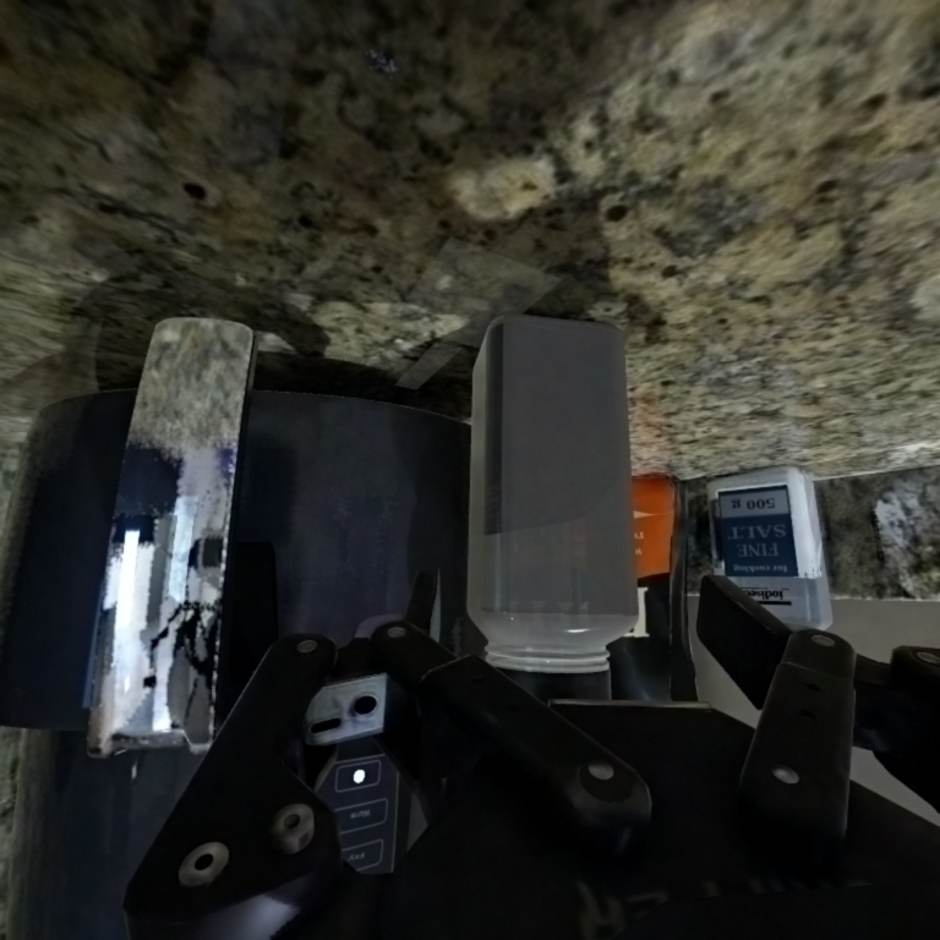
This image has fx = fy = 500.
axial distance tip to the small grey bottle seen at x=531, y=515:
1.1 centimeters.
gripper tip distance to the spot at pixel x=661, y=269:
11.2 centimeters.
finger-to-spot at pixel x=872, y=618 gap:
41.3 centimeters.
the small grey bottle seen at x=531, y=515 alignment move from the gripper axis:
1.0 centimeters to the left, 2.0 centimeters up.
lateral correction for the spot at pixel x=59, y=316:
Left.
the spot at pixel x=59, y=316 distance to camera:
21.0 centimeters.
